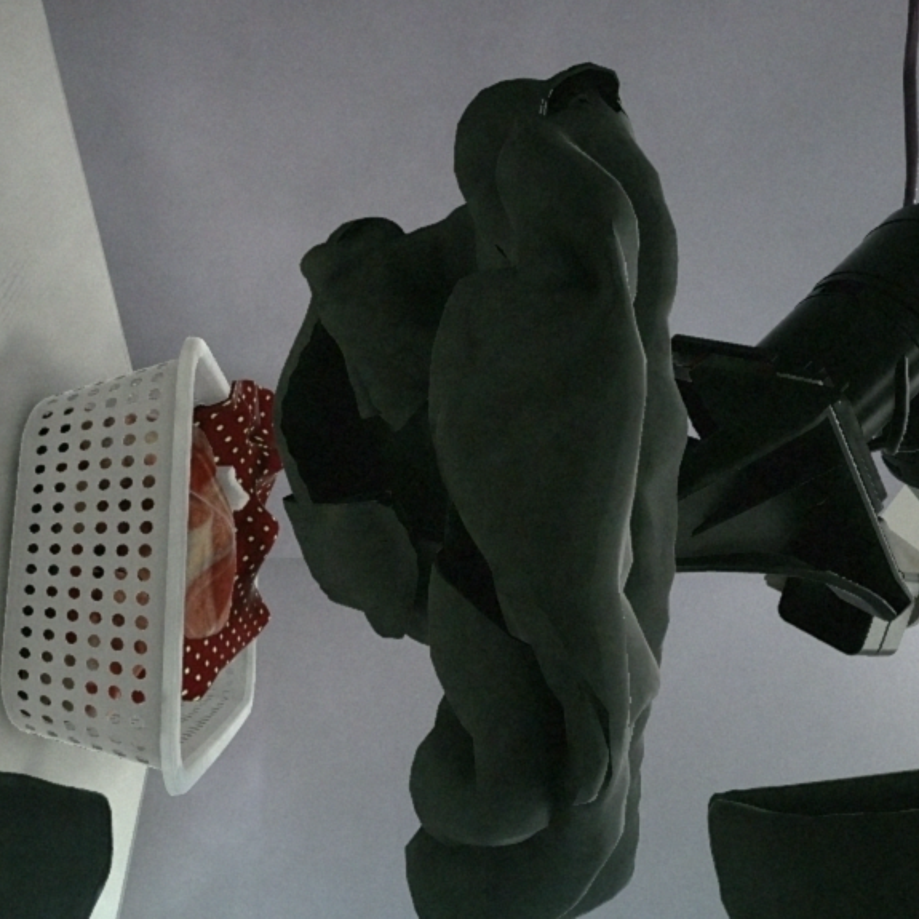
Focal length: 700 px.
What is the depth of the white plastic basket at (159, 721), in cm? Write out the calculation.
Real span: about 21.8 cm
Edges: (127, 372), (127, 760)
Span in the image = 760 - 372 = 388 px
Distance from the camera = focal length * real span / span in the image = 700 * 21.8 / 388 = 39.3 cm
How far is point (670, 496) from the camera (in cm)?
18.4
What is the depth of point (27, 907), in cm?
7.6
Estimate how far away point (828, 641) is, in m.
0.303
